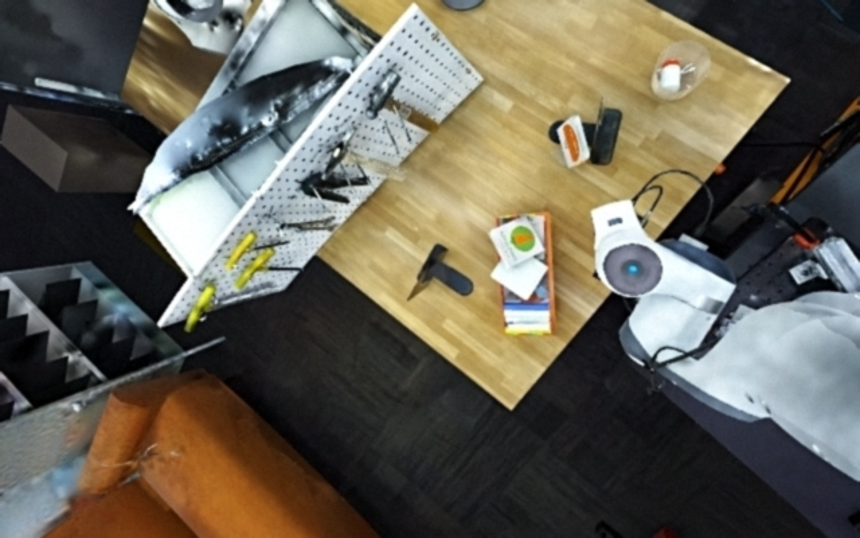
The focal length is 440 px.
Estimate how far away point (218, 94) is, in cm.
79.2
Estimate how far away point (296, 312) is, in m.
2.223
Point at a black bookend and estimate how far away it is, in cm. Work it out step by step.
Location: (601, 144)
Edges: (591, 161), (604, 107)
Apparent span = √((604 − 591)² + (161 − 107)²) = 56 px
True span ≈ 12.0 cm
Distance from the camera = focal length × true span ÷ apparent span = 440 × 12.0 ÷ 56 = 94.3 cm
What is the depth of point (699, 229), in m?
0.693
